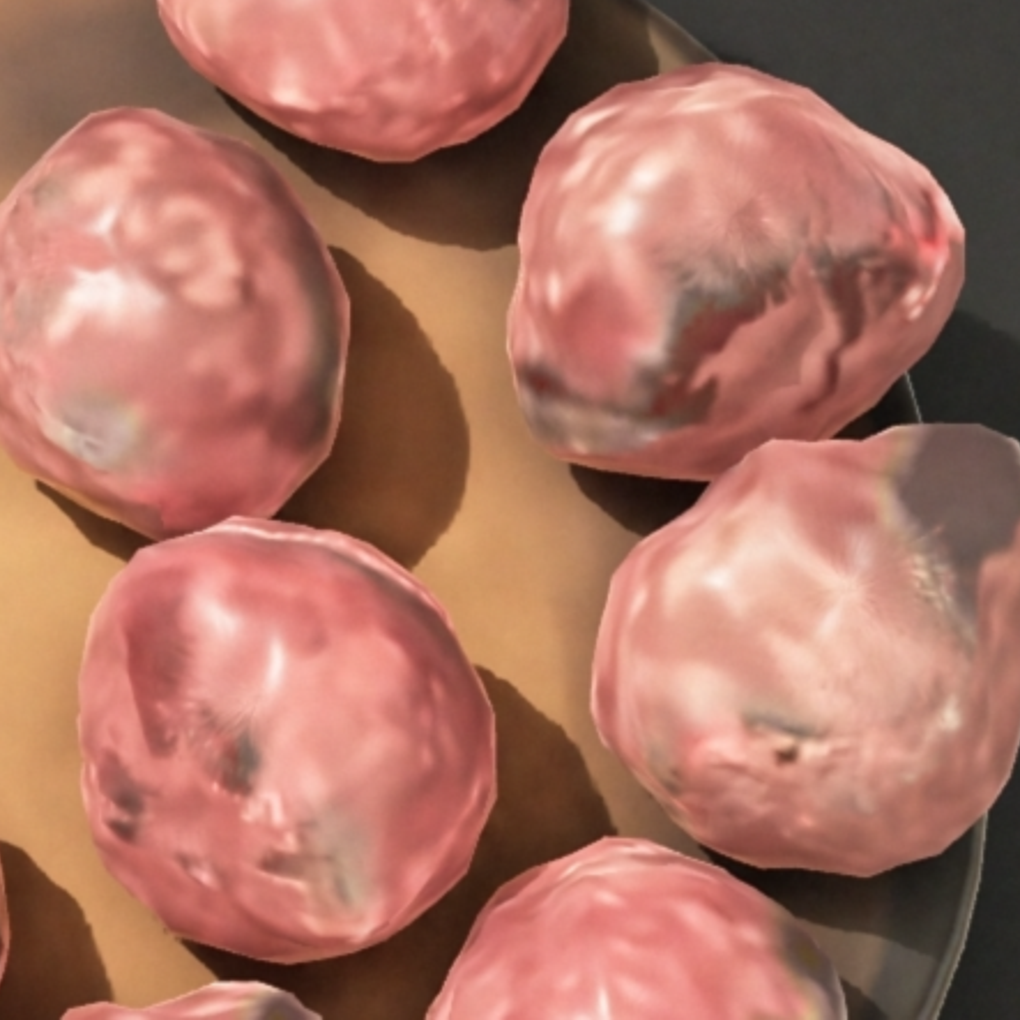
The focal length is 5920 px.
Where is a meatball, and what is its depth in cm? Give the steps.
Pixel: (728, 325)
Edges: (520, 245), (953, 309)
Apparent span = √((953 - 520)² + (309 - 245)²) = 438 px
Physical span ≈ 7.0 cm
Distance from the camera = focal length · physical span / apparent span = 5920 · 7.0 / 438 = 94.6 cm
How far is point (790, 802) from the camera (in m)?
0.886
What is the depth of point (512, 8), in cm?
93.0
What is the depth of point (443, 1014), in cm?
88.3
